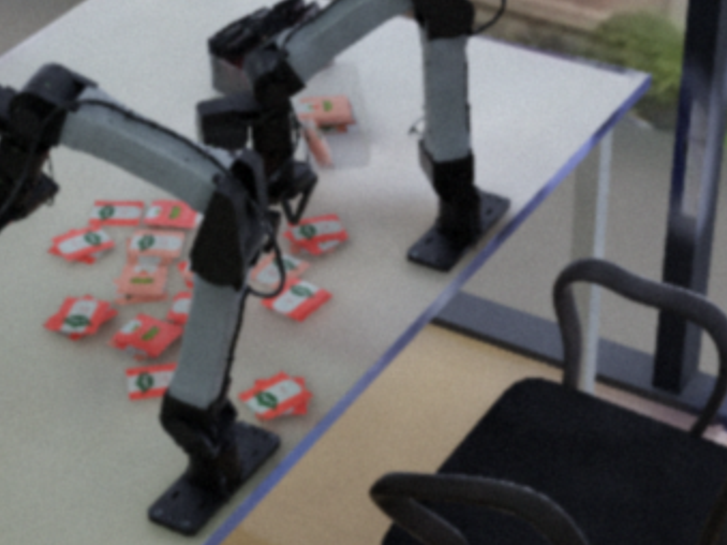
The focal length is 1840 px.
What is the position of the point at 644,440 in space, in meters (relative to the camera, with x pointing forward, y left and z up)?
(2.745, -0.419, -0.251)

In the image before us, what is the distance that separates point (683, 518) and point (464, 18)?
0.777 meters

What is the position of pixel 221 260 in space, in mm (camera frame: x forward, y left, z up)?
(1988, 153, 13)

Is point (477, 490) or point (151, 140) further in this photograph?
point (477, 490)

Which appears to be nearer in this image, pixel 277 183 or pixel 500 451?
pixel 277 183

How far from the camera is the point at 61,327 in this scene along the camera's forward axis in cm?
250.1

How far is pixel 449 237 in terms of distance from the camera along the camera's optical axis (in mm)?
2653

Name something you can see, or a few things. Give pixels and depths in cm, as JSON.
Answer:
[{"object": "pink tea packet", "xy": [131, 280], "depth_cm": 259.3}]

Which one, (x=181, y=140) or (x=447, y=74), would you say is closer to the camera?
(x=181, y=140)

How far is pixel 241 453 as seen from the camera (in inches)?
89.70

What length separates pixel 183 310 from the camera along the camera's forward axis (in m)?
2.533

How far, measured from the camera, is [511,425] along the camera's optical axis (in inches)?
109.39

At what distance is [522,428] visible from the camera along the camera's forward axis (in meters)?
2.774

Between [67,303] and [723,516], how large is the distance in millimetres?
943

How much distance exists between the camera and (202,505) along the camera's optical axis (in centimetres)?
220.7

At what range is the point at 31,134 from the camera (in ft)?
6.443

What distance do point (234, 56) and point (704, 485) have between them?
99.3 centimetres

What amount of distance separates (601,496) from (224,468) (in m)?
0.681
